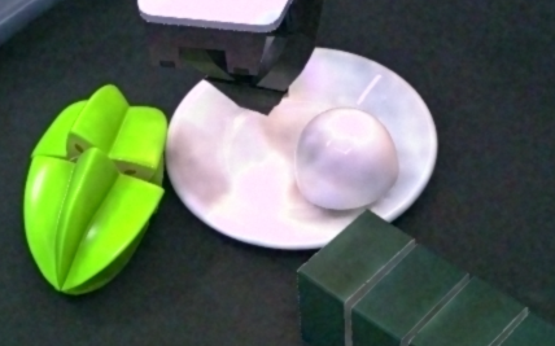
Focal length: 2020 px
From where the picture was taken, the green toy food near (77, 252) is about 0.695 m away.
Judging by eye, the point at (232, 279) is 0.716 m from the camera.
The photo places the point at (521, 71) at a depth of 0.777 m.
The camera is separated from the point at (23, 299) by 0.714 m.
